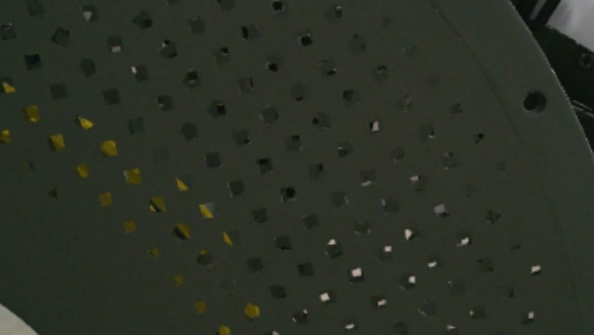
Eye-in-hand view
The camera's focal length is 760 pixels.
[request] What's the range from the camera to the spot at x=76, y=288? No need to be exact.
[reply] 10 centimetres.
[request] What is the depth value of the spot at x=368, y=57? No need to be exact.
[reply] 9 centimetres.
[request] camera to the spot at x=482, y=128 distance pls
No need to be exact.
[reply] 9 centimetres.
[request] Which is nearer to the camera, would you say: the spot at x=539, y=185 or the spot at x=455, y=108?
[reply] The spot at x=539, y=185.
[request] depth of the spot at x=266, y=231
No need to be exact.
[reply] 10 centimetres.
